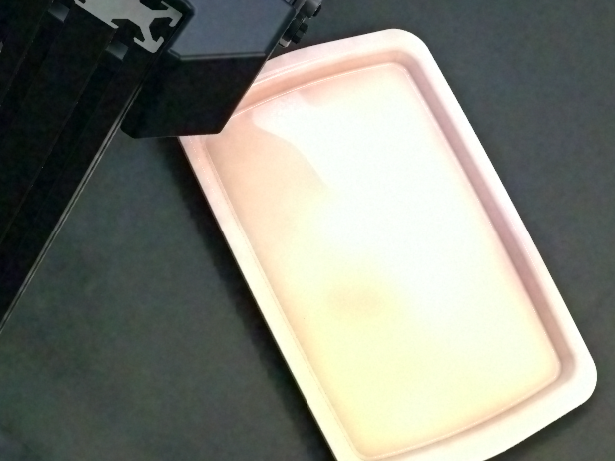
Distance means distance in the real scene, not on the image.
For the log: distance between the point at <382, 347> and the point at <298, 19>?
They're about 45.4 centimeters apart.
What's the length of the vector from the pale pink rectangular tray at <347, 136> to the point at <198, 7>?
They're about 51.9 centimeters apart.
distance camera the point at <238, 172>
Around 118.7 centimeters.
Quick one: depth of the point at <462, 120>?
Approximately 122.3 centimeters.
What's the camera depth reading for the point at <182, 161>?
Around 118.4 centimeters.
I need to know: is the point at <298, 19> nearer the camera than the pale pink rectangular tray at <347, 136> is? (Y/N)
Y.
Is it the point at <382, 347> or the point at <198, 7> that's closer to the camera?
That would be the point at <198, 7>.
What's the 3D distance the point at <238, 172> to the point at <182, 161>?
Estimated: 2.8 centimeters.
